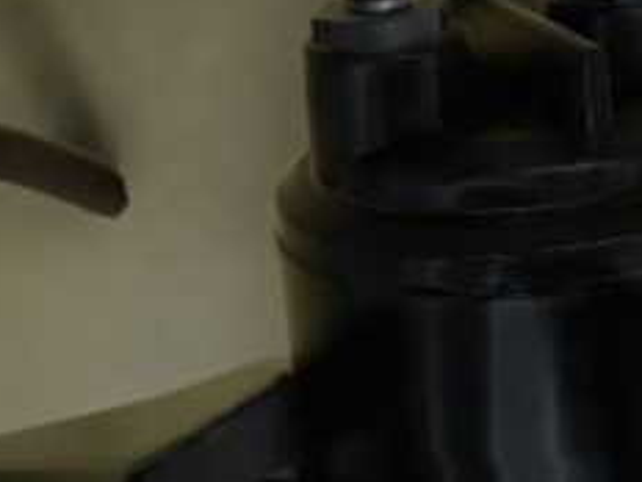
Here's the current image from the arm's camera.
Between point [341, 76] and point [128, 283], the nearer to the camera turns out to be point [341, 76].
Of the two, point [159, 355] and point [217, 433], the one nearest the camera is point [217, 433].
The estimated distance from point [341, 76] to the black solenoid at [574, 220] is 2.5cm.
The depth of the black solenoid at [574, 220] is 17.4cm.
